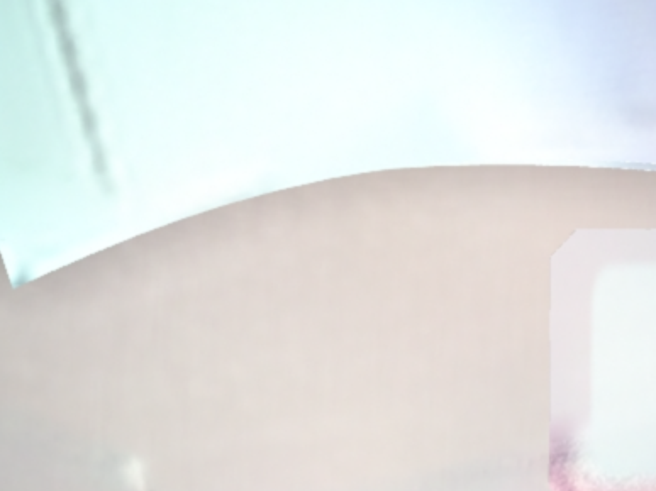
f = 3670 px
Along the camera's viewing axis, the surface at (287, 136) is 0.422 m out.
From where the picture was taken, the surface at (175, 151) is about 0.418 m away.
The distance from the surface at (287, 136) to the surface at (431, 92) is 0.018 m.
Looking through the camera, the surface at (339, 109) is about 0.423 m away.
The distance of the surface at (339, 109) from the surface at (68, 71) is about 0.032 m.
